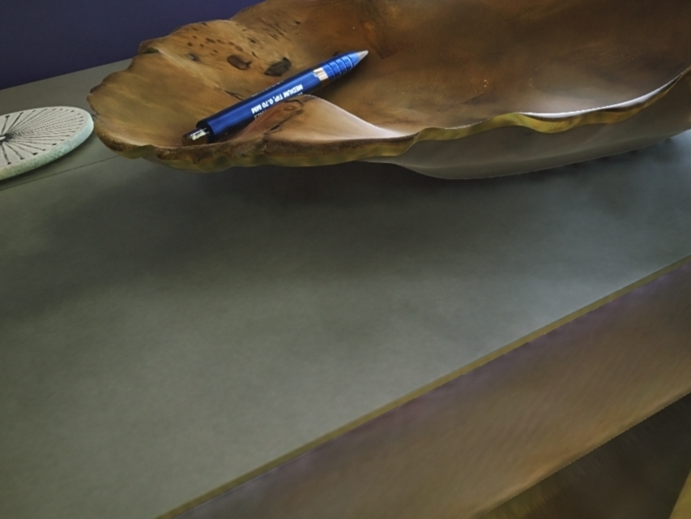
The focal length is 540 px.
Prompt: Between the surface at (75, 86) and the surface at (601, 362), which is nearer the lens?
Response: The surface at (601, 362)

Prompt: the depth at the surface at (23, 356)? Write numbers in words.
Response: Seventeen centimetres

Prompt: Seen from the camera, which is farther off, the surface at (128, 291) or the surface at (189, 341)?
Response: The surface at (128, 291)

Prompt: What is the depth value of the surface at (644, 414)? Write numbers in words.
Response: Twenty-two centimetres

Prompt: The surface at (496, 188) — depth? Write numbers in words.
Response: Twenty-two centimetres

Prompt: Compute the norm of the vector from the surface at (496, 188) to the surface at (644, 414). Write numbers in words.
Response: Eleven centimetres

